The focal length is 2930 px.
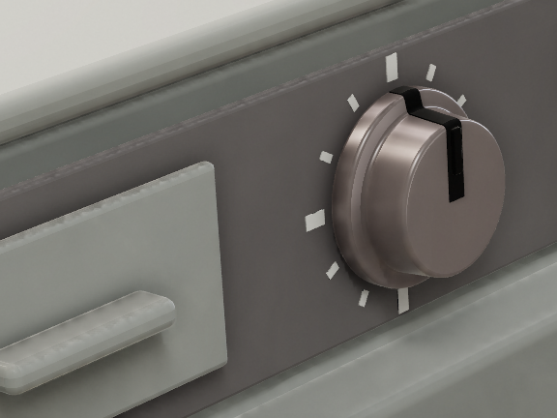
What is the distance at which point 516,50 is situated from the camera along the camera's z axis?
735 mm

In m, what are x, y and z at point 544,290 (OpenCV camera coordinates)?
(0.069, 0.021, 0.754)

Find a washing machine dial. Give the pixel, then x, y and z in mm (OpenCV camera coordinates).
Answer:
(437, 183), at (38, -6, 691)

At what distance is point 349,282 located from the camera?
70.4cm

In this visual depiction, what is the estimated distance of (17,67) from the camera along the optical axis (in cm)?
63.3

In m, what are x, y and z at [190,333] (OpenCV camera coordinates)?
(-0.020, 0.028, 0.658)

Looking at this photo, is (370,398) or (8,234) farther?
(370,398)

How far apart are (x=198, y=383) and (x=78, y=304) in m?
0.051

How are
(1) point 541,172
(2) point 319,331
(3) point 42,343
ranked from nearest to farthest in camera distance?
1. (3) point 42,343
2. (2) point 319,331
3. (1) point 541,172

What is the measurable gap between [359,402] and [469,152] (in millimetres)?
65

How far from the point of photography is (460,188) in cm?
69.8

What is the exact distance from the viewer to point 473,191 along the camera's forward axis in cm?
70.2

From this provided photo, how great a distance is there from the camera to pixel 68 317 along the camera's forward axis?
0.629 metres

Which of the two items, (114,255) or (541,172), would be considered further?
(541,172)

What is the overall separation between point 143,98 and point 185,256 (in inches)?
1.45

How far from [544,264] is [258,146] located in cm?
12.3

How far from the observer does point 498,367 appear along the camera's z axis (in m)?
0.729

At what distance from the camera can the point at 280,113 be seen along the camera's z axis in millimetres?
674
